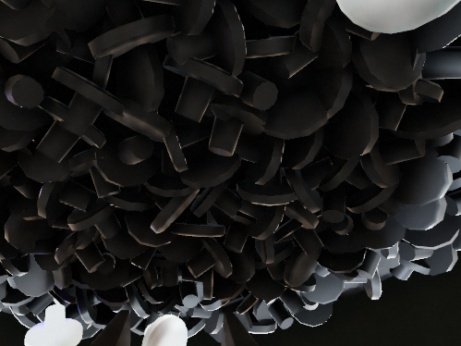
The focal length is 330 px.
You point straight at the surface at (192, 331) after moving 0.5 centimetres right and 1.3 centimetres down.
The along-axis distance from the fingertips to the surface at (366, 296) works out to 1.3 centimetres.
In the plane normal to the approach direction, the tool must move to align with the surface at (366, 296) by 6.6 centimetres right and 0.0 centimetres up.
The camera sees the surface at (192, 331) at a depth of 11.5 centimetres.
